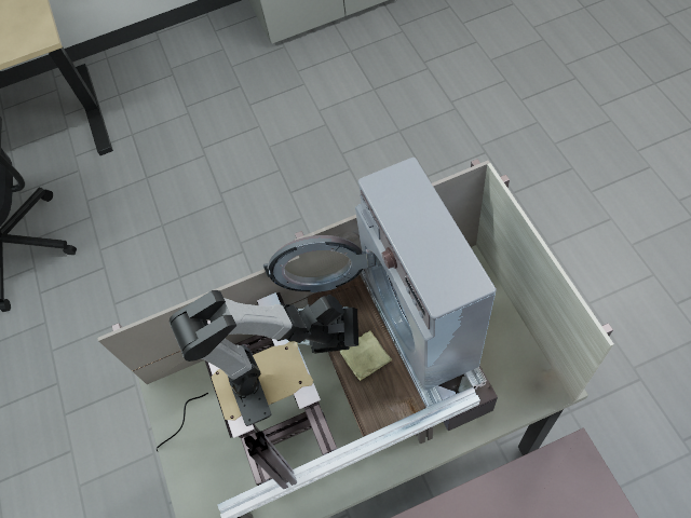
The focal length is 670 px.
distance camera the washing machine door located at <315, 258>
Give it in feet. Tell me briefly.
Close to 5.4 ft.
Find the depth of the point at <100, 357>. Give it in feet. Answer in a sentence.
That's 9.3 ft.
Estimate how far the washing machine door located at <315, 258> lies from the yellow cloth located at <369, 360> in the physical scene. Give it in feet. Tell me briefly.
Around 1.1 ft.
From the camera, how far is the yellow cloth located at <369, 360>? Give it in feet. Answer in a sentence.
I'd say 5.8 ft.
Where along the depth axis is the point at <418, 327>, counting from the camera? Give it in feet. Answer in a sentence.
The point at <418, 327> sits about 4.6 ft away.
